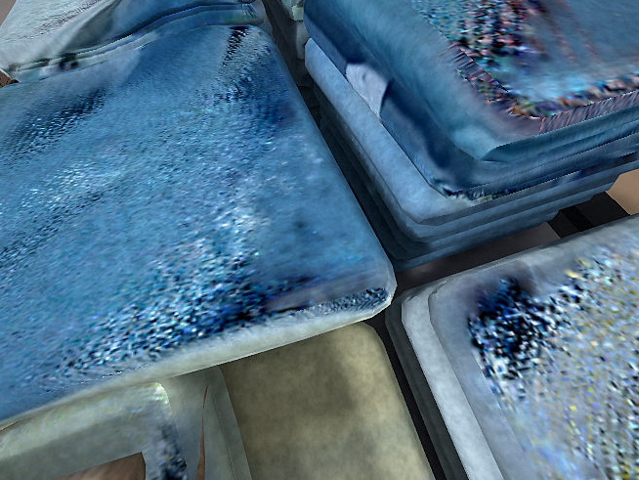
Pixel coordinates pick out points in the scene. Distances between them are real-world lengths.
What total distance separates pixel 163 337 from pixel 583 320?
152mm

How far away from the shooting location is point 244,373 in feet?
0.37

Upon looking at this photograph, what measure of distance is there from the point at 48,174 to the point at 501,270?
0.701 feet

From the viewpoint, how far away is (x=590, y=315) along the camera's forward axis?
0.09 metres

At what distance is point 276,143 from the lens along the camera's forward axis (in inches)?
4.53

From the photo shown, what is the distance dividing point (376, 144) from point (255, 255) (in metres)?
0.09

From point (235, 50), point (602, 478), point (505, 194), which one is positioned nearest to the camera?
point (602, 478)

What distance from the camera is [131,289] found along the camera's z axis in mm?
86

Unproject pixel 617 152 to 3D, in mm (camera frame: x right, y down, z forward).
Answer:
(160, -47, 114)

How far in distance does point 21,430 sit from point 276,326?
0.279 ft

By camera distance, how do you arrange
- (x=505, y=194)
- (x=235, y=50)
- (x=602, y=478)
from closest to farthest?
(x=602, y=478)
(x=505, y=194)
(x=235, y=50)

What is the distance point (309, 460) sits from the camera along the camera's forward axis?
101mm

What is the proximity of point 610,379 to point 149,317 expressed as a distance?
15.8 cm

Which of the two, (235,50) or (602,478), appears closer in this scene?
(602,478)

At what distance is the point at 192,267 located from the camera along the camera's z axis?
3.47 inches

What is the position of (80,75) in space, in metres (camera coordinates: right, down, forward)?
(-0.142, -0.099, 0.138)

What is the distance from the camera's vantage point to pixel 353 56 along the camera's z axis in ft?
0.41

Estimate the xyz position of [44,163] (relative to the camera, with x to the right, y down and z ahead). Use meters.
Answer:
(-0.134, -0.038, 0.116)

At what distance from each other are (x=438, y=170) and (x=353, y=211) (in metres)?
0.04

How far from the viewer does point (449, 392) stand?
10.1 cm

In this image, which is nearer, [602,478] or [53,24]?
[602,478]

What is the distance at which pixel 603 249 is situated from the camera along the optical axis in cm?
9.7

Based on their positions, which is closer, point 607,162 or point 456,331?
point 456,331
